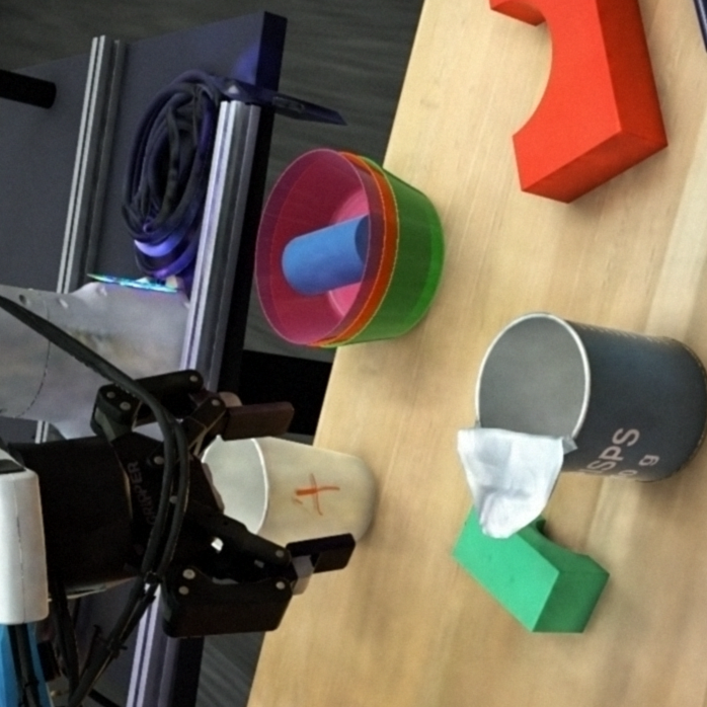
In the real scene, point (514,356) and the orange bowl at (388,256) are separated by 147mm, point to point.
Point (4,146) sits 1666mm from the camera.
The orange bowl at (388,256) appears at a camera distance of 839mm.
The distance between the lens and point (537,170) is 772mm.
